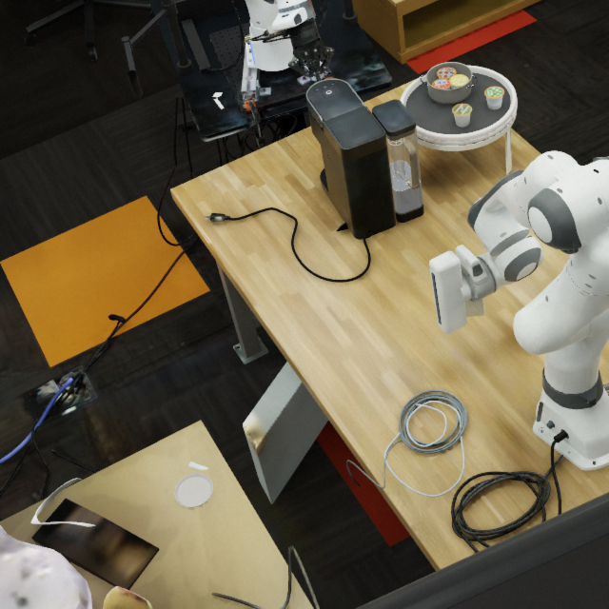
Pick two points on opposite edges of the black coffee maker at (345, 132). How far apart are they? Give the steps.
Actual size ≈ 42.0 cm
Edge pixels: (324, 79), (385, 230)
Size in the image = √((385 − 324)² + (230 − 79)²) = 163 px
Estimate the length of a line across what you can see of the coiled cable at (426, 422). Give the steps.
Actual size ≈ 15.1 cm
Edge pixels: (398, 422), (467, 422)
Size in the image = 467 − 398 = 69 px
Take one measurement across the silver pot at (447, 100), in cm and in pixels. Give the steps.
Actual size ≈ 13.0 cm
Edge pixels: (430, 97), (469, 67)
Size in the image = √((469 − 430)² + (97 − 67)²) = 49 px
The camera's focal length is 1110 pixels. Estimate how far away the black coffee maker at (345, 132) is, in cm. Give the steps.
Distance from the camera = focal length × actual size / size in the image = 1110 × 42.0 / 163 = 286.0 cm
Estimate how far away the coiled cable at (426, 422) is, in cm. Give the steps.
Distance from the camera = focal length × actual size / size in the image = 1110 × 15.1 / 69 = 242.9 cm
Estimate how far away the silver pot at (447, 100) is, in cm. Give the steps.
Distance from the camera = focal length × actual size / size in the image = 1110 × 13.0 / 49 = 294.5 cm
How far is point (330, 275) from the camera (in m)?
2.833
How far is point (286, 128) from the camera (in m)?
3.437
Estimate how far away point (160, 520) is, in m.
2.310
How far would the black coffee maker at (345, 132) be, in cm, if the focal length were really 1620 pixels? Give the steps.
Distance from the camera = focal length × actual size / size in the image = 1620 × 42.0 / 163 = 417.4 cm
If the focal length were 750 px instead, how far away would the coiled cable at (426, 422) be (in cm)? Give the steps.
Distance from the camera = focal length × actual size / size in the image = 750 × 15.1 / 69 = 164.1 cm
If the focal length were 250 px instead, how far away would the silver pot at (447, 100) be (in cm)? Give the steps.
Distance from the camera = focal length × actual size / size in the image = 250 × 13.0 / 49 = 66.3 cm
